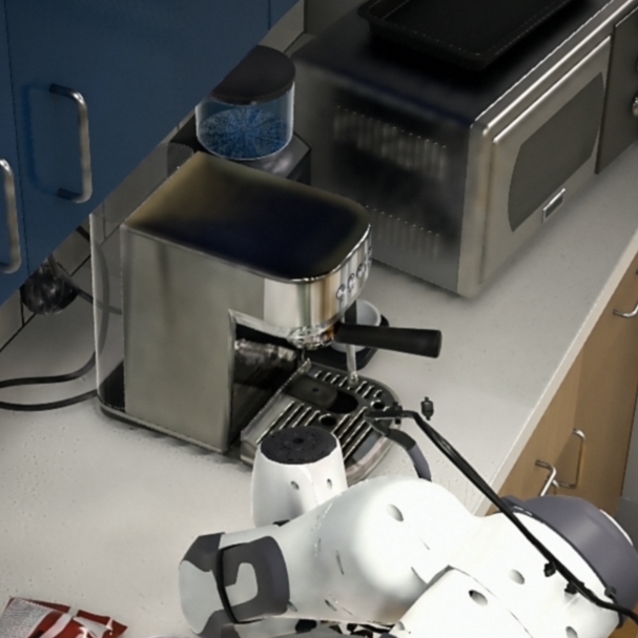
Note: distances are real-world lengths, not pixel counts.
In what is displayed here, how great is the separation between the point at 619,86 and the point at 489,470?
2.124ft

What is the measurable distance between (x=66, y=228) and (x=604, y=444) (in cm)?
154.2

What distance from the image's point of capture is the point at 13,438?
2324mm

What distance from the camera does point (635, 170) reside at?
2.785 m

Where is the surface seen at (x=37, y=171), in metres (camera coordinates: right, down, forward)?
(-0.226, -0.118, 1.597)

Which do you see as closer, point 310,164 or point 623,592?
point 623,592

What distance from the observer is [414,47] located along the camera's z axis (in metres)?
2.502

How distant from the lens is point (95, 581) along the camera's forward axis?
7.044 feet

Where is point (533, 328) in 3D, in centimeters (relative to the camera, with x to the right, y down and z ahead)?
(27.0, 1.2, 250.4)

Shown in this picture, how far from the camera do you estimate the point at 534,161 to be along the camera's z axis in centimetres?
251.2

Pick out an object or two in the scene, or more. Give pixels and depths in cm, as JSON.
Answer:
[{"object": "filter holder", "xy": [402, 340], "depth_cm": 216.1}, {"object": "drip tray", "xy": [261, 431], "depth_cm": 227.3}]

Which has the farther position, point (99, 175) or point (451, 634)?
point (99, 175)

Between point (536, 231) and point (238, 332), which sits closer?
point (238, 332)

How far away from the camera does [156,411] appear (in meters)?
2.290

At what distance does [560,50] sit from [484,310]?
1.120ft

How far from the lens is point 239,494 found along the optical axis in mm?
2258

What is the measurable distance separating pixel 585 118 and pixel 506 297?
0.267 metres

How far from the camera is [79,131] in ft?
5.214
